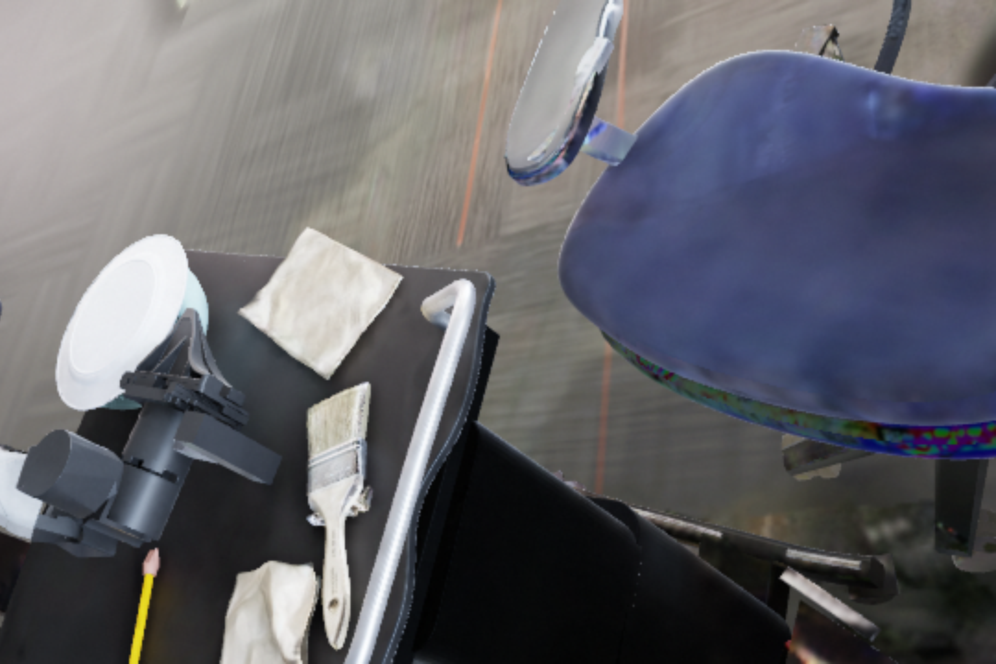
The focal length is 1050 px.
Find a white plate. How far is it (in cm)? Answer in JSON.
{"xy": [148, 314], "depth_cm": 98.3}
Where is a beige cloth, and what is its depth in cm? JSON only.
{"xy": [303, 288], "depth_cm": 97.3}
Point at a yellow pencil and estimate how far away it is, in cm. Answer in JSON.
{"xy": [146, 592], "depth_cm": 91.0}
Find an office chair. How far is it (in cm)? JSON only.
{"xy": [814, 249], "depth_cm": 89.1}
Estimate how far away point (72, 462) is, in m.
0.809
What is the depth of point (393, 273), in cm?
89.7
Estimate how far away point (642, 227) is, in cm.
100.7
